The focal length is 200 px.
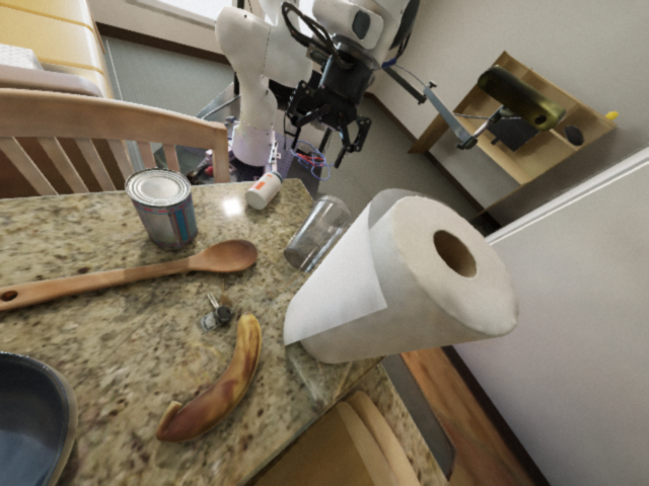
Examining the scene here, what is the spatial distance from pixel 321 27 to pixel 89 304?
0.48m

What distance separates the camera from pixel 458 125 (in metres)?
0.53

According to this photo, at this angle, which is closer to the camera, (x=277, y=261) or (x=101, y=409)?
(x=101, y=409)

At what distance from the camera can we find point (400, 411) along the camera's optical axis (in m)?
0.47

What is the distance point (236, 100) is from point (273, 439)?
1357 millimetres

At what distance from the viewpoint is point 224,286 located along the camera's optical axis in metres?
0.36

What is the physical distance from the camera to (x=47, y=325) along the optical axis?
0.26 m

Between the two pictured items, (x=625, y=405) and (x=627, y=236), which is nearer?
(x=627, y=236)

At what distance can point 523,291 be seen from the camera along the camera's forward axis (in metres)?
1.17

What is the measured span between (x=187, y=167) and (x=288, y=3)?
0.65 m

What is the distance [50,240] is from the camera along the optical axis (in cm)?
30.0

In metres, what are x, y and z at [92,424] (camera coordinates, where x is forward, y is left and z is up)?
(0.229, 0.260, -0.204)

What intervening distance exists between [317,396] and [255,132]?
755 mm

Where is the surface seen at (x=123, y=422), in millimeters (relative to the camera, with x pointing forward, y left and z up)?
(237, 234, -210)

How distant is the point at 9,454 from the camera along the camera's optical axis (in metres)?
0.20

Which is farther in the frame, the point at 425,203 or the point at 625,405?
the point at 625,405

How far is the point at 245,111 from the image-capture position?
64.8 cm
